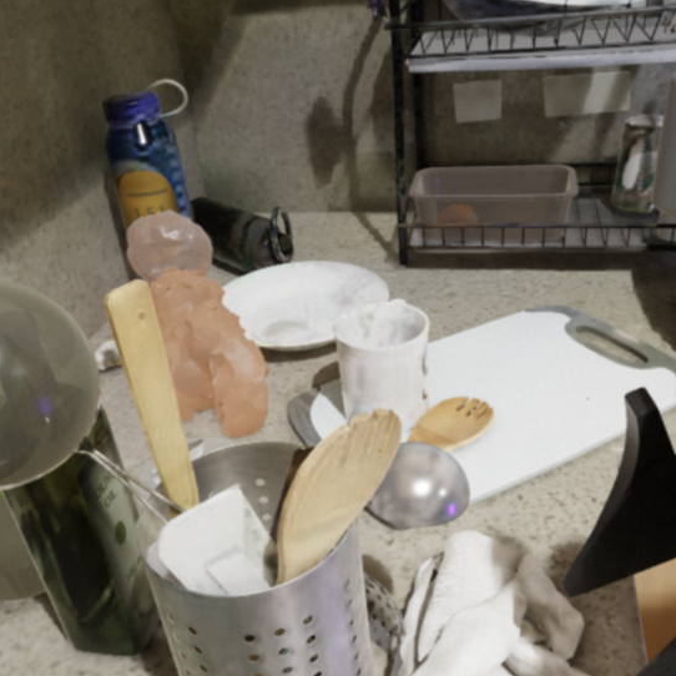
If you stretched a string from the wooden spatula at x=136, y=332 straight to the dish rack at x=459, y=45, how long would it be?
82.5cm
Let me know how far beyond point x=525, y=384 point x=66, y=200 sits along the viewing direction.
13.8cm
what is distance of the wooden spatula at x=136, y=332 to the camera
37.7cm
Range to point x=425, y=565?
57.3cm
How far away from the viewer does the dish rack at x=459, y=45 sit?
104.5cm
